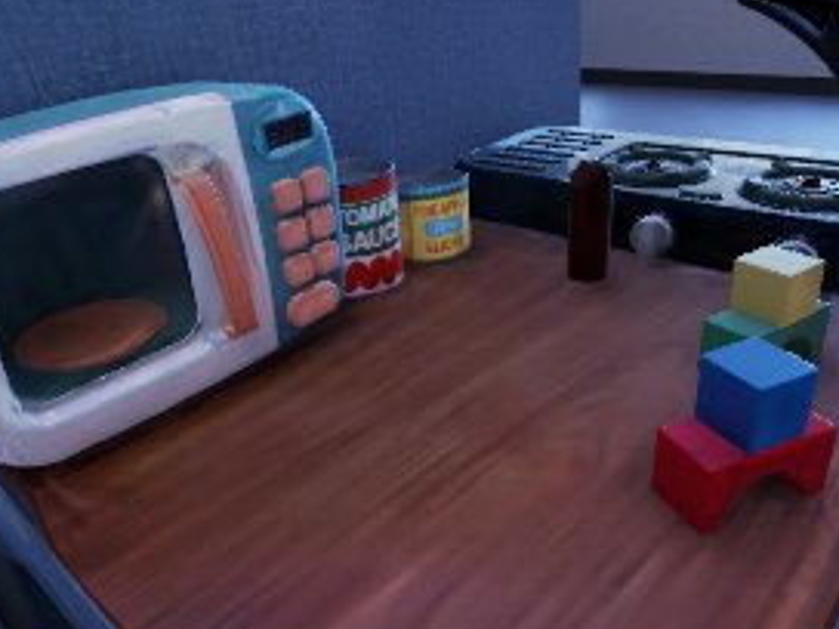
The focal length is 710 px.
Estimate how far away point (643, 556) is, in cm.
26.8
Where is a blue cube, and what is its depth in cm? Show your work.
Position in the image: (738, 377)
Edge pixels: (740, 449), (765, 342)
Size in pixels = √((765 - 740)² + (449 - 342)²) = 110 px
True size ≈ 4.3 cm
Depth = focal length × true size / size in pixels = 710 × 4.3 / 110 = 27.8 cm
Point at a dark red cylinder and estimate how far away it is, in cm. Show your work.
Position in the image: (590, 198)
Edge pixels: (586, 283), (593, 163)
Size in pixels = √((593 - 586)² + (283 - 163)²) = 120 px
True size ≈ 7.9 cm
Depth = focal length × true size / size in pixels = 710 × 7.9 / 120 = 46.7 cm
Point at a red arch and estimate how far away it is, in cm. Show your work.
Position in the image: (692, 470)
Edge pixels: (651, 477), (826, 472)
Size in pixels = √((826 - 651)² + (477 - 472)²) = 175 px
True size ≈ 6.7 cm
Depth = focal length × true size / size in pixels = 710 × 6.7 / 175 = 27.2 cm
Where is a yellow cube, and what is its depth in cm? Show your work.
Position in the image: (775, 297)
Edge pixels: (764, 323), (785, 250)
Size in pixels = √((785 - 764)² + (323 - 250)²) = 76 px
True size ≈ 3.8 cm
Depth = focal length × true size / size in pixels = 710 × 3.8 / 76 = 35.5 cm
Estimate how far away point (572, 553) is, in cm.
27.2
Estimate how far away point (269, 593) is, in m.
0.266
